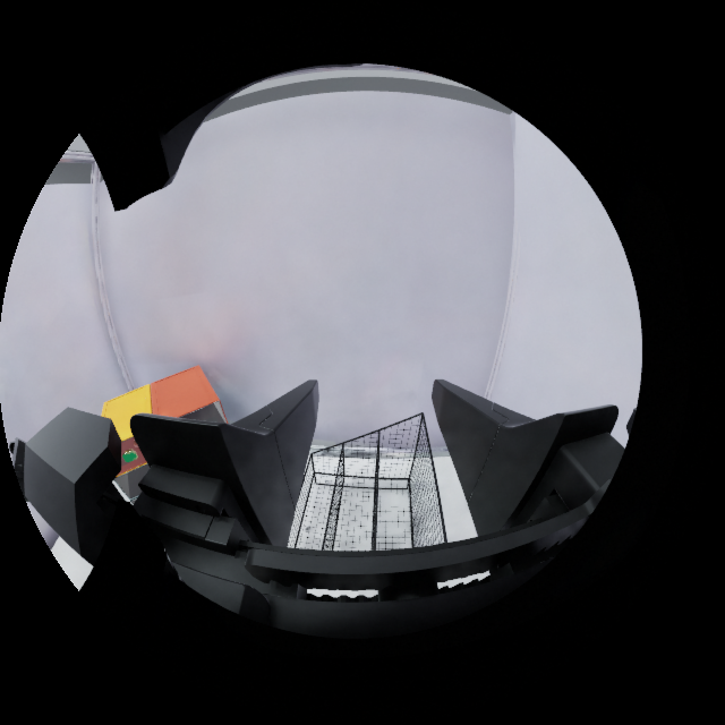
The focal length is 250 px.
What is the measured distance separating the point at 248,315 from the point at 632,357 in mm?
744

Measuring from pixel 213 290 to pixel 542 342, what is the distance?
2.477ft

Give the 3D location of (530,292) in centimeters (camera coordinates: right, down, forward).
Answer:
(35.1, -14.5, 42.9)

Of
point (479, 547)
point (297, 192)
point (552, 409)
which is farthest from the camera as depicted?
point (297, 192)

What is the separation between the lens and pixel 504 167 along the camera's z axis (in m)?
0.390

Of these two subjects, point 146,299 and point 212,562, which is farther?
point 146,299

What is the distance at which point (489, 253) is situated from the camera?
490mm

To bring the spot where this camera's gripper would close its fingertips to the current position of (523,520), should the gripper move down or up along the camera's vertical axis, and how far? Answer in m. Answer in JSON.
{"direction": "down", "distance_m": 0.032}

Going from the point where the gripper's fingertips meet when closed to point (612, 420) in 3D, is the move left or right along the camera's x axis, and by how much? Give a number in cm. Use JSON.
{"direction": "right", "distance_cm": 6.2}

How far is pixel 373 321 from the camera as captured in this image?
1.887 ft

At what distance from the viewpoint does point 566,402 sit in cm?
32.1

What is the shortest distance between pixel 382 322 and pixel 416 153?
15.84 inches

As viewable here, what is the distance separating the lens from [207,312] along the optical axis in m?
0.569

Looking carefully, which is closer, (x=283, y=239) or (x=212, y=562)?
(x=212, y=562)

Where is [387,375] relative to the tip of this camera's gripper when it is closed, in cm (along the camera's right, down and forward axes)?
(5.8, 2.0, 52.2)

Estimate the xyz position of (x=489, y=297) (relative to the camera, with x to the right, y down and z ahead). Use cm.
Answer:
(30.6, -15.7, 53.7)

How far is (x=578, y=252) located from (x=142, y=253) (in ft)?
3.363

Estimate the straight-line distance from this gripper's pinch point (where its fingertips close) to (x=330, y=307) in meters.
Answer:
0.476

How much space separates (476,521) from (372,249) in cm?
52.6

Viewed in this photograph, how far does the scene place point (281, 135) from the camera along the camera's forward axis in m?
0.378

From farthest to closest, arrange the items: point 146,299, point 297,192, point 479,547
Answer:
point 146,299 > point 297,192 > point 479,547

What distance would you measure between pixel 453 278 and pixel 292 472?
21.73 inches

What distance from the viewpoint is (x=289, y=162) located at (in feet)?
1.350

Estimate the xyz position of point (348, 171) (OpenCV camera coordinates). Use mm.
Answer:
(-30, -404, 424)

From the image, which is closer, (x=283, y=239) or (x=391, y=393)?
(x=283, y=239)

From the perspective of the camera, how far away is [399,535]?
0.439 metres

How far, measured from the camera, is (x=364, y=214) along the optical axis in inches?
18.45
